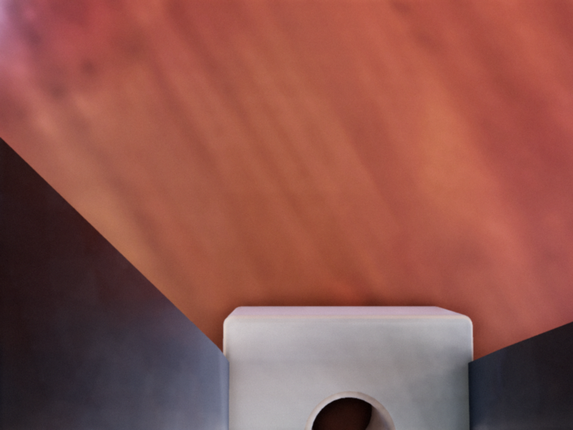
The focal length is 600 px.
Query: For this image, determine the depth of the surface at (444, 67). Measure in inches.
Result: 3.6 inches
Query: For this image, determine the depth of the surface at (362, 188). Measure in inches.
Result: 3.5 inches
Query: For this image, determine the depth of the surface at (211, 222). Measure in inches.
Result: 3.5 inches
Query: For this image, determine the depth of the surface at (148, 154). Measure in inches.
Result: 3.5 inches
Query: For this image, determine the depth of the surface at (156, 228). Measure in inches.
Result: 3.5 inches
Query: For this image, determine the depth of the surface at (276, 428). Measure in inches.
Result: 2.8 inches
